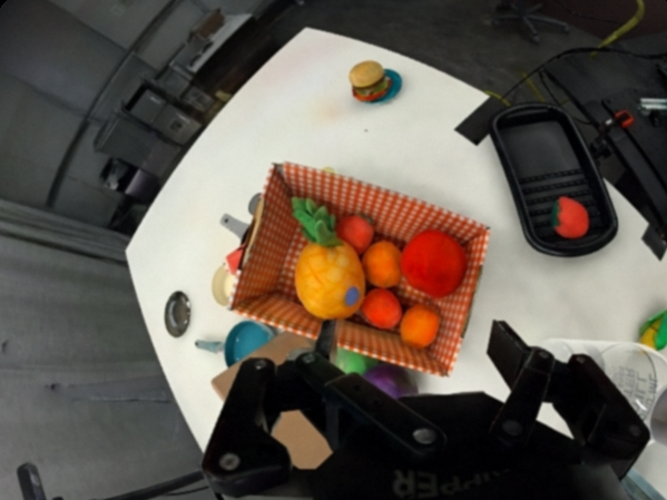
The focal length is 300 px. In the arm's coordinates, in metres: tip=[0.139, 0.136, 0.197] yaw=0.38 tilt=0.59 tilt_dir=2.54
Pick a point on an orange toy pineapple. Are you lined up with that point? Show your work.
Orange toy pineapple: pixel (336, 288)
Spot straight below the gripper: (442, 330)
Offset right in the picture: about -0.104 m
Offset up in the picture: about 0.042 m
Picture right, in the arm's axes = (cos(yaw), sin(yaw)) = (cos(0.38), sin(0.38)) = (0.929, 0.371)
Picture up, in the arm's axes = (-sin(yaw), cos(yaw)) = (-0.371, 0.929)
Move = offset right * picture right + offset up * picture up = -0.104 * (0.929, 0.371) + 0.042 * (-0.371, 0.929) = (-0.112, 0.000) m
New position = tip + move = (0.139, 0.136) + (-0.112, 0.000) = (0.027, 0.136) m
Distance to move = sqrt((-0.112)^2 + 0.000^2) = 0.112 m
Lined up (within 0.02 m)? 0.112 >= 0.02, so no
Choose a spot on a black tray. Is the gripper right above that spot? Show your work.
Black tray: pixel (563, 162)
Spot straight below the gripper: (442, 330)
Offset right in the picture: about 0.211 m
Offset up in the picture: about 0.245 m
Picture right, in the arm's axes = (cos(yaw), sin(yaw)) = (cos(0.38), sin(0.38)) = (0.929, 0.371)
Picture up, in the arm's axes = (-sin(yaw), cos(yaw)) = (-0.371, 0.929)
Move = offset right * picture right + offset up * picture up = 0.211 * (0.929, 0.371) + 0.245 * (-0.371, 0.929) = (0.105, 0.306) m
New position = tip + move = (0.139, 0.136) + (0.105, 0.306) = (0.244, 0.442) m
Distance to move = sqrt(0.105^2 + 0.306^2) = 0.324 m
Lined up (within 0.02 m)? 0.324 >= 0.02, so no
